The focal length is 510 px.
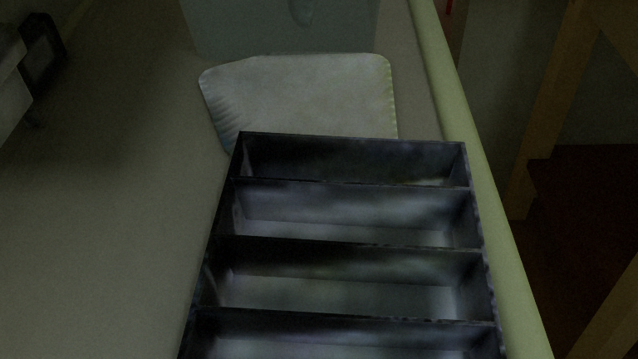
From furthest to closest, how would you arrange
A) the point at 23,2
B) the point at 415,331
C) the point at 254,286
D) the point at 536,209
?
1. the point at 536,209
2. the point at 23,2
3. the point at 254,286
4. the point at 415,331

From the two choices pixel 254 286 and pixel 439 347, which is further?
pixel 254 286

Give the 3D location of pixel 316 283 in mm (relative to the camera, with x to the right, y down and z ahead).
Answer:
(-2, 84, 412)

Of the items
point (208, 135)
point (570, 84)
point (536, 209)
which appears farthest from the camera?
point (536, 209)

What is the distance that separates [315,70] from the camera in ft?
2.06

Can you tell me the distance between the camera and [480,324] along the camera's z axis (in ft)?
1.09

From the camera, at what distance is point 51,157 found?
0.54m

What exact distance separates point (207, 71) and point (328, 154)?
0.24 metres

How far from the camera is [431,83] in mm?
599

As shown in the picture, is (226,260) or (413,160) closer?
(226,260)

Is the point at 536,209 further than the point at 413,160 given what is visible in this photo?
Yes

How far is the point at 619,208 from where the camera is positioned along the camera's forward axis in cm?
127.8

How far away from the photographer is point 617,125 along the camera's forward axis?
57.14 inches

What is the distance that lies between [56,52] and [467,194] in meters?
0.54

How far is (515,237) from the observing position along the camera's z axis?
5.093 ft

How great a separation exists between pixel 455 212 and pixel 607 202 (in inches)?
41.61

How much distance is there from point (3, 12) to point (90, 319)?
39.5cm

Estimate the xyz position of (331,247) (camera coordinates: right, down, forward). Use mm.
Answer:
(10, 51, 383)

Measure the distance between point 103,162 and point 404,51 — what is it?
389mm

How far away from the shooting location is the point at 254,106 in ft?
1.90

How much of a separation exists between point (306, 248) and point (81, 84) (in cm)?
41.2

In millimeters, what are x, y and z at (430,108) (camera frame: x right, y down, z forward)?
(126, -80, 578)

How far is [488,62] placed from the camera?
131.0 centimetres
